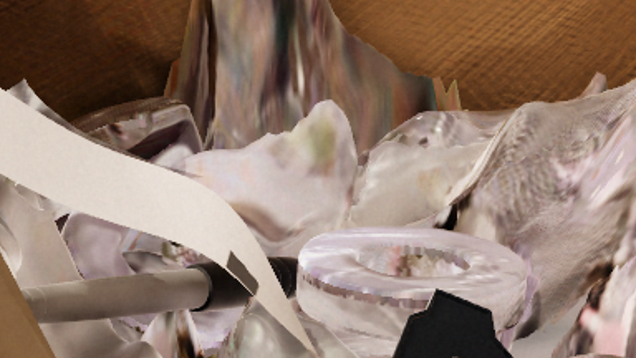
**Question:** Could you estimate how far the spot at (269, 154) is from the camera, in mm? Leave out the unit.
**Answer:** 894

**Question:** What's the straight distance from the spot at (406, 33) over to the spot at (269, 154), in mm? Leave out the unit.
**Answer:** 73

**Question:** Are the camera and the spot at (212, 14) separated by more than 2000 mm? Write 1 for yes and 0 for no.
**Answer:** 0

**Question:** The spot at (365, 259) is how far from the camera, in mm? Leave out the unit.
**Answer:** 830

**Question:** If I'm looking through this camera, how far away is the spot at (406, 33), in mm? Leave out the unit.
**Answer:** 930

**Question:** how far is it the spot at (371, 201) to the spot at (202, 164)
Answer in mm. Leave out the unit.
**Answer:** 60

